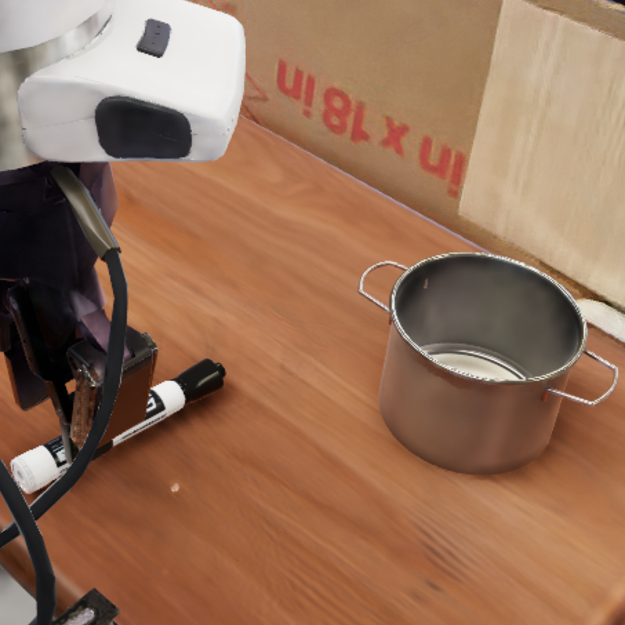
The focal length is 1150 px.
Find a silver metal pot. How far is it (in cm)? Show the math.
Location: (442, 389)
Edges: (473, 252), (513, 470)
Span in the image = sqrt((513 - 473)**2 + (470 - 252)**2) = 222 px
Actual span ~ 11.3 cm
Distance = focal length * actual span / span in the image = 1150 * 11.3 / 222 = 58.5 cm
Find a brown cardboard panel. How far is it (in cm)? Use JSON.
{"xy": [576, 131], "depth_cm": 64.5}
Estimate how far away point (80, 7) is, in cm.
36.6
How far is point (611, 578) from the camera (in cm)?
52.9
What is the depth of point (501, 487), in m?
0.566
